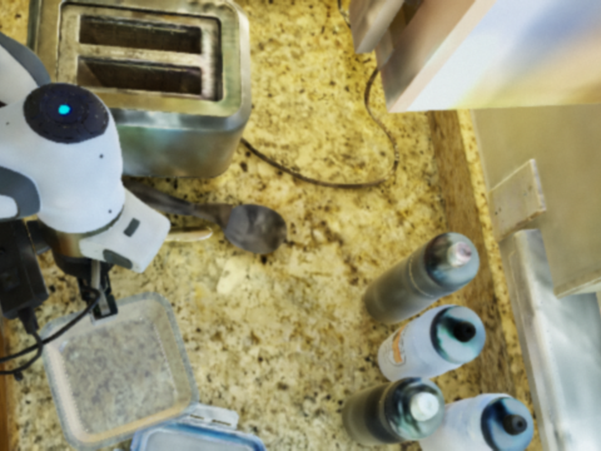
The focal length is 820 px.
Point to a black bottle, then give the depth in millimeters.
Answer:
(372, 420), 986 millimeters

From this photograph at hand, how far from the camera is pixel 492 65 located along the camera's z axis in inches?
25.93

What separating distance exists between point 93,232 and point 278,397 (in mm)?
404

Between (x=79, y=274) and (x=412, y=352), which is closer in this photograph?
(x=79, y=274)

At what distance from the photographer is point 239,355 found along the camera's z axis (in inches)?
43.23

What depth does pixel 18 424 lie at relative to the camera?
1.009 m

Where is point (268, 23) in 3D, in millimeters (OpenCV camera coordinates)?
(-49, -309, 1259)

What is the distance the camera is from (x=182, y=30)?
1024mm

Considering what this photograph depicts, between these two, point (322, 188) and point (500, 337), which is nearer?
point (500, 337)

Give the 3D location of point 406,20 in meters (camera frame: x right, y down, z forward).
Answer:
(0.090, -0.175, 0.700)

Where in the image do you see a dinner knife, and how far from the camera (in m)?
(195, 234), 1.124 m

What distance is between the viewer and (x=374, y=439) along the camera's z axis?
1005 millimetres

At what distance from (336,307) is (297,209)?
0.151 m

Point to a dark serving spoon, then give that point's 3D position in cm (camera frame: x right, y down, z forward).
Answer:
(267, 228), at (-4.6, 0.4, 115.0)

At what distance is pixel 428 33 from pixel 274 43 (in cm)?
65.6

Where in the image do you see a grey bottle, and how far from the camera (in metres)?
(392,300), 1.063 metres

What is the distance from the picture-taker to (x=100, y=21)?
100.6cm

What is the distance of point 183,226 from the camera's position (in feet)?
3.715

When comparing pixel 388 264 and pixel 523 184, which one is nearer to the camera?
pixel 523 184

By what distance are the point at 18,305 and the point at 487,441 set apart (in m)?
0.528

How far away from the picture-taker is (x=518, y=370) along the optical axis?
42.47 inches
